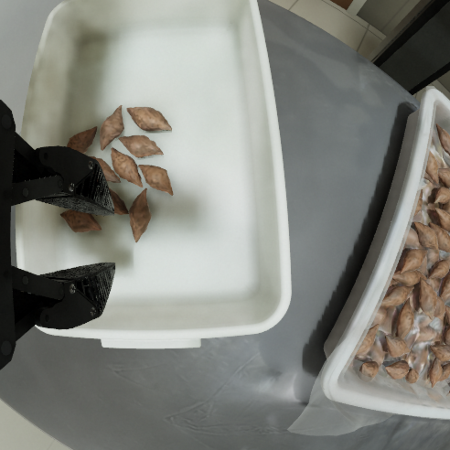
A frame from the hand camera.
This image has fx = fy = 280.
1. I need the distance from the fingertips to pixel (223,24). [millimeters]
310 mm
2. Checking: how far is pixel (255,441) from my camera right now? [millimeters]
278 mm
3. Pixel (33,362) sideways from the fingers: how far? [millimeters]
167 mm to the left
4. sideways move needed to align with pixel (255,441)? [millimeters]
123 mm to the right
5. Find how much pixel (255,441) is above or below the end effector axis, per the wrist camera. [millimeters]
280 mm down
6. To point directly at pixel (33,362), which way does the arm need to shift in the wrist camera view, upward or downward?
down
